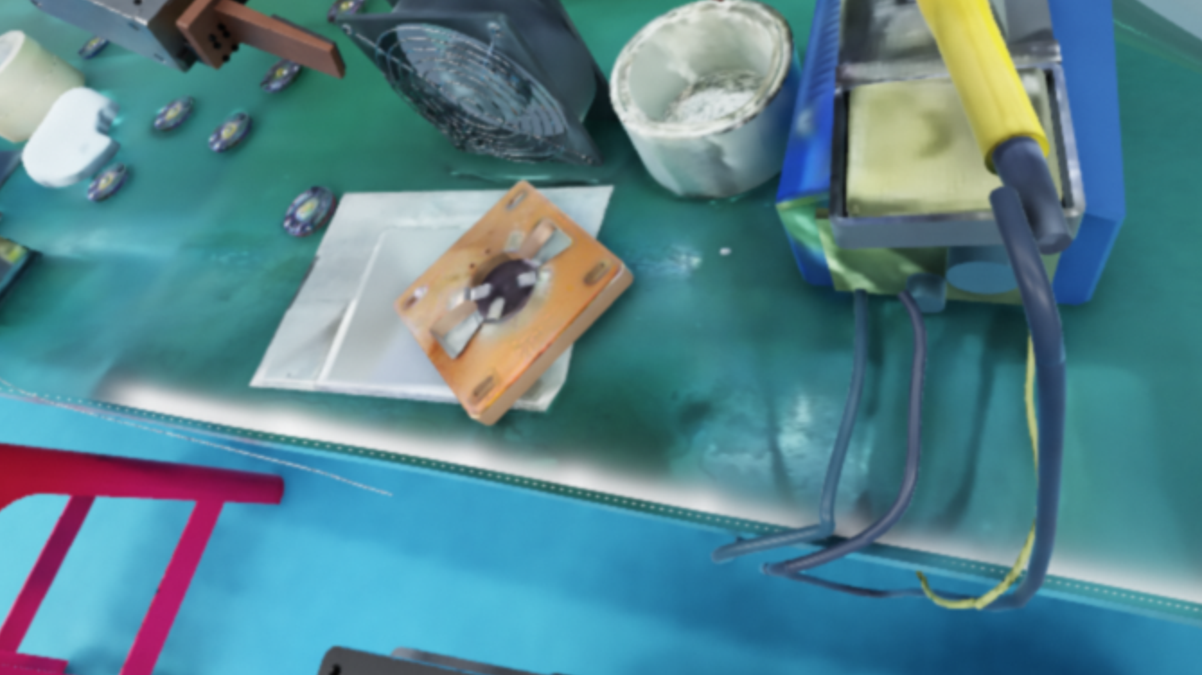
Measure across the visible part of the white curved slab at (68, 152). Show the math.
Actual size ~ 10.0 cm
Opposite edges: (45, 186), (107, 97)
Apparent size = sqrt((107 - 45)**2 + (186 - 97)**2) = 108 px
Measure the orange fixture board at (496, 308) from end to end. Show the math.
Actual size ~ 10.8 cm
Opposite edges: (436, 369), (580, 226)
Apparent size = sqrt((580 - 436)**2 + (369 - 226)**2) = 203 px
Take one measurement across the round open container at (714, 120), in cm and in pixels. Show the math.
Actual size ~ 11.3 cm
Opposite edges: (686, 5), (733, 195)
Apparent size = sqrt((733 - 686)**2 + (195 - 5)**2) = 196 px
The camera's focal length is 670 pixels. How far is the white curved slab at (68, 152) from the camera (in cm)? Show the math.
Distance from the camera = focal length * actual size / apparent size = 670 * 10.0 / 108 = 62.0 cm
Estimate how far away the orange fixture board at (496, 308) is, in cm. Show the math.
Distance from the camera = focal length * actual size / apparent size = 670 * 10.8 / 203 = 35.6 cm
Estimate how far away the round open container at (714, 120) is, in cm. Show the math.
Distance from the camera = focal length * actual size / apparent size = 670 * 11.3 / 196 = 38.6 cm
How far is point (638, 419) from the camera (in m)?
0.32
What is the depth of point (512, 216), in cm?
39.5
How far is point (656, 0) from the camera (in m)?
0.48
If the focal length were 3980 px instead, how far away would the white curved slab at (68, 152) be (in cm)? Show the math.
Distance from the camera = focal length * actual size / apparent size = 3980 * 10.0 / 108 = 368.5 cm
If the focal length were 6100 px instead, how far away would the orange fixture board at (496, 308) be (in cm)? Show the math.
Distance from the camera = focal length * actual size / apparent size = 6100 * 10.8 / 203 = 324.5 cm
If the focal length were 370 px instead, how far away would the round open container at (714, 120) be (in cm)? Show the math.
Distance from the camera = focal length * actual size / apparent size = 370 * 11.3 / 196 = 21.3 cm
